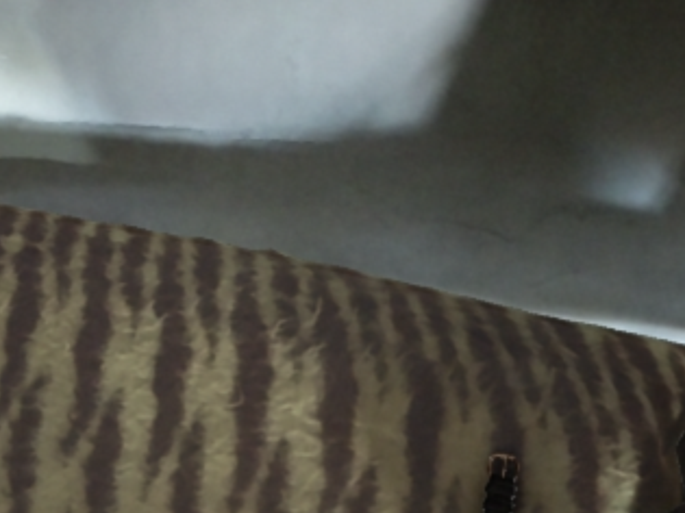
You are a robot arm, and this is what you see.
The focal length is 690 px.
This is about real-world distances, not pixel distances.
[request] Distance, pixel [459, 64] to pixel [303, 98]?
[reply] 8.8 cm
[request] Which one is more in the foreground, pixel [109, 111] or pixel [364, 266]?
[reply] Pixel [109, 111]
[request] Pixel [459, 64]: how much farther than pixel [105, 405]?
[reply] 7.0 cm
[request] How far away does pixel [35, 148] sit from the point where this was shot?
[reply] 42.5 cm
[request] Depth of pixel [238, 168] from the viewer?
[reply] 42.7 cm
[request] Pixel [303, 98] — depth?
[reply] 37.5 cm
